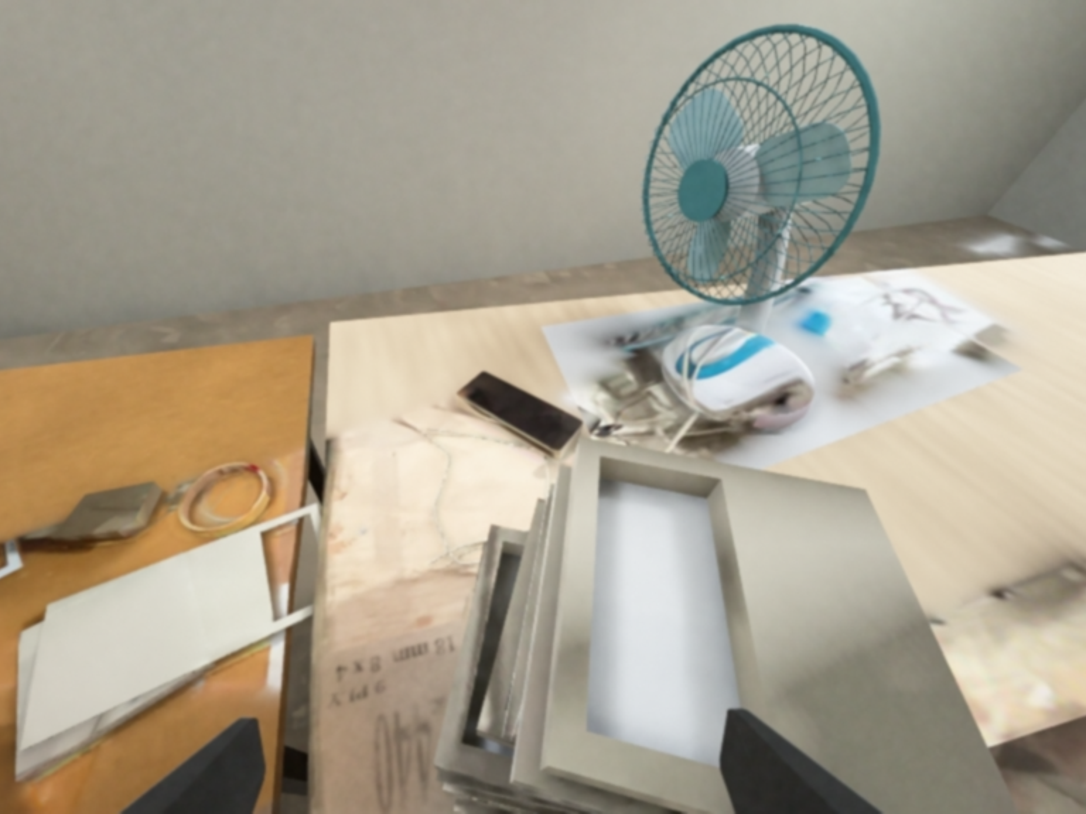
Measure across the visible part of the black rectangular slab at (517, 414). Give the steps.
Real size ≈ 16.2 cm
Edges: (463, 387), (573, 442)
Size in pixels = sqrt((573 - 463)^2 + (442 - 387)^2) = 123 px
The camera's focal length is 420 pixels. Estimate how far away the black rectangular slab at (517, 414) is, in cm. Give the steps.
Depth = focal length * real size / size in pixels = 420 * 16.2 / 123 = 55.3 cm
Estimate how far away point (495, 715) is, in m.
0.181
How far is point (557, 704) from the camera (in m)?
0.122
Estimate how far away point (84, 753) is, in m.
0.325
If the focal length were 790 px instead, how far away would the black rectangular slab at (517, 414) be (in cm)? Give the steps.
Depth = focal length * real size / size in pixels = 790 * 16.2 / 123 = 104.0 cm
